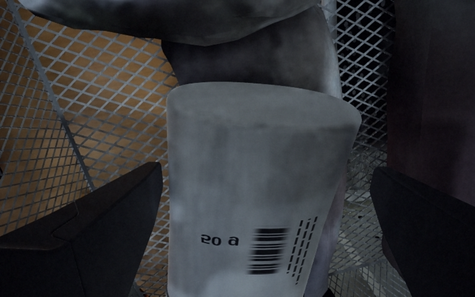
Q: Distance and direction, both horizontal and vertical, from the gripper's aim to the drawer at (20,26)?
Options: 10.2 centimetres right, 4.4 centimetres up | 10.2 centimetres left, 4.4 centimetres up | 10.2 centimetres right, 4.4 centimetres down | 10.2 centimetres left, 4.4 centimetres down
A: 10.2 centimetres left, 4.4 centimetres up
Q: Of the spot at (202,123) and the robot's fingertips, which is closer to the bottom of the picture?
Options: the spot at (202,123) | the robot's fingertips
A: the robot's fingertips
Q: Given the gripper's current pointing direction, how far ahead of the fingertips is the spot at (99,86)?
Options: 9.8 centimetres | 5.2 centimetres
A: 5.2 centimetres
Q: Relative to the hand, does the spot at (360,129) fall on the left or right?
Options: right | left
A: right
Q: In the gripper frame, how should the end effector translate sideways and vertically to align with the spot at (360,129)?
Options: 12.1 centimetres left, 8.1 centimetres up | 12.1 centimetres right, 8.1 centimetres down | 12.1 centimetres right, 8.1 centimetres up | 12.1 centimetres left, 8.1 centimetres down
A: 12.1 centimetres right, 8.1 centimetres down
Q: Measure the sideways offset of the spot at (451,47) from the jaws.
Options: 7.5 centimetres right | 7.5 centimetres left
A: 7.5 centimetres right
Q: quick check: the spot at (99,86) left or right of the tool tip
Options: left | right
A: left
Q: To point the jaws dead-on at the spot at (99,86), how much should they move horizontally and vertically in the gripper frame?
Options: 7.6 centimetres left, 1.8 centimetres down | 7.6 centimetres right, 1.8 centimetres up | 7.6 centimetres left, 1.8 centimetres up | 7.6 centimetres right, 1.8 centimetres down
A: 7.6 centimetres left, 1.8 centimetres up
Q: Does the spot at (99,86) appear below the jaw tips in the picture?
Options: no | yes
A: no
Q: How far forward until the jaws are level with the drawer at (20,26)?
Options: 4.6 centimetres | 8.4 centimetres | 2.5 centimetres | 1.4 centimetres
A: 4.6 centimetres
